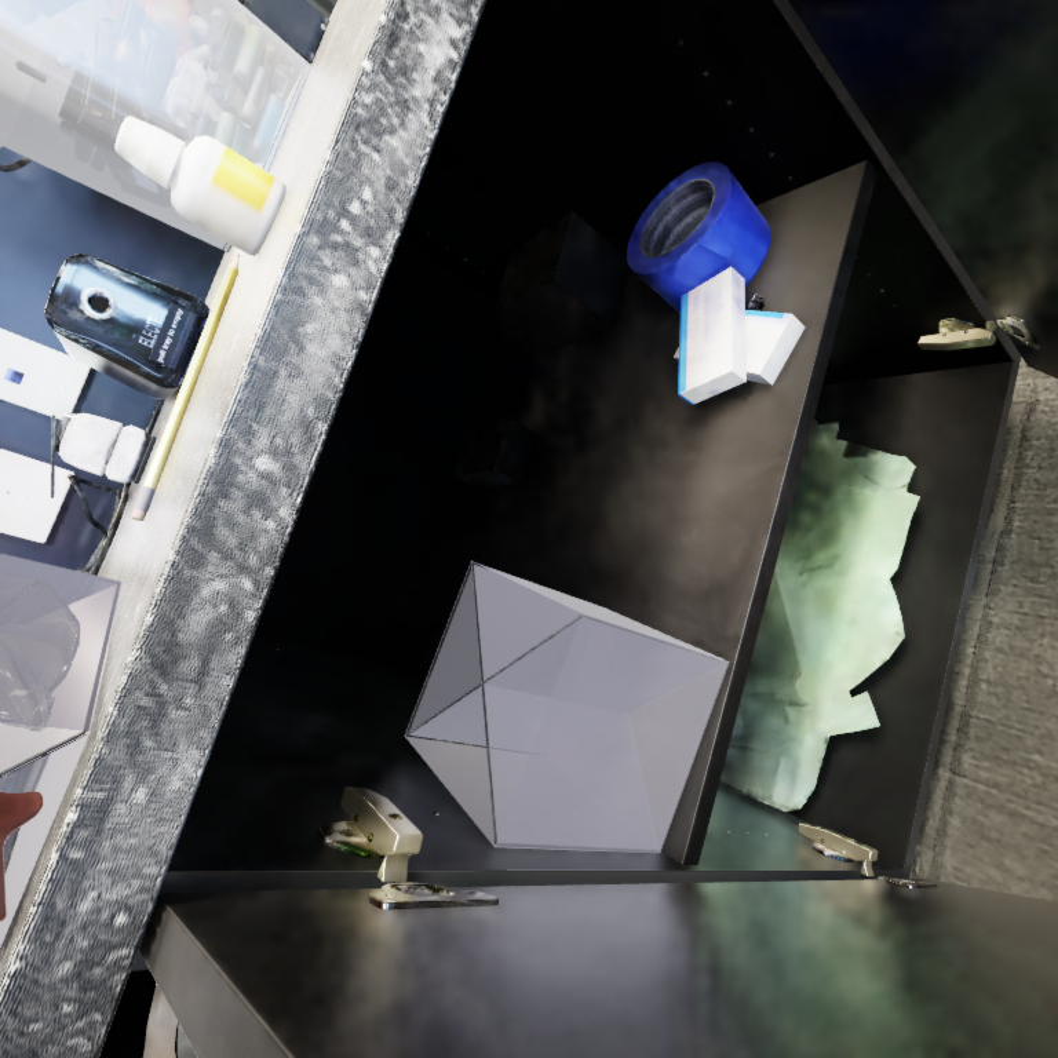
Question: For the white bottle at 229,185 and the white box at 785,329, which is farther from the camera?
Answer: the white box

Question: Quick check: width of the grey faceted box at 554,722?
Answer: about 21.6cm

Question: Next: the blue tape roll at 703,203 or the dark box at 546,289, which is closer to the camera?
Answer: the blue tape roll

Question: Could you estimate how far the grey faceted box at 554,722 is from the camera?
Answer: about 37.4cm

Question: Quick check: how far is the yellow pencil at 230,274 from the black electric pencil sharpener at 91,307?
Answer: about 17.4cm

